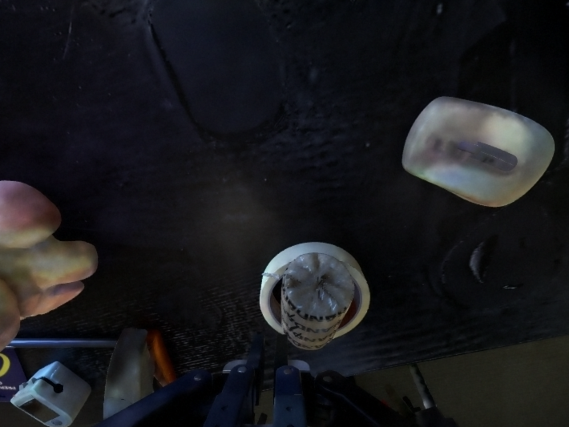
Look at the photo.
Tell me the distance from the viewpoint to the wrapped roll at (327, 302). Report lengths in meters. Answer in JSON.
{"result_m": 0.176}
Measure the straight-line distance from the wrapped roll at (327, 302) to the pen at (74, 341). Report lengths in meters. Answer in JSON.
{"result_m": 0.269}
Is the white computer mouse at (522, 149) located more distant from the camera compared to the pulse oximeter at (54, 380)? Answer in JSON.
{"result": false}
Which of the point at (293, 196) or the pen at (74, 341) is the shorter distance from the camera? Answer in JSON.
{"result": "point at (293, 196)"}
